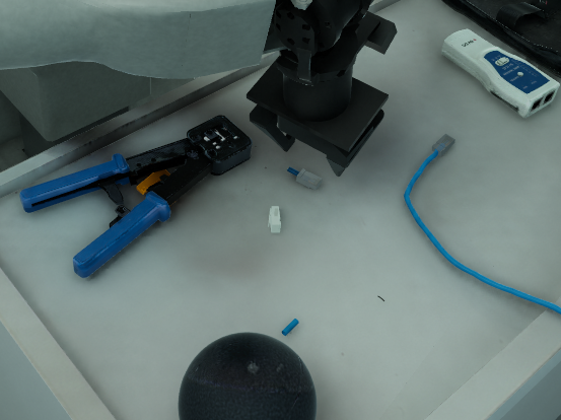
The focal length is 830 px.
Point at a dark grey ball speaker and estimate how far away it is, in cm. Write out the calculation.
Location: (230, 418)
Endpoints: (177, 405), (316, 405)
Size in the image = 316 - 177 = 139 px
Real size ≈ 9.5 cm
Distance = focal length · real size / size in the image = 830 · 9.5 / 139 = 56.7 cm
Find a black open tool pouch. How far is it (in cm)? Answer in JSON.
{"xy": [537, 28], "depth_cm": 100.9}
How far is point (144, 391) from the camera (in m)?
0.639
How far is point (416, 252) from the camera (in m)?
0.756
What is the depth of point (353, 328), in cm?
69.3
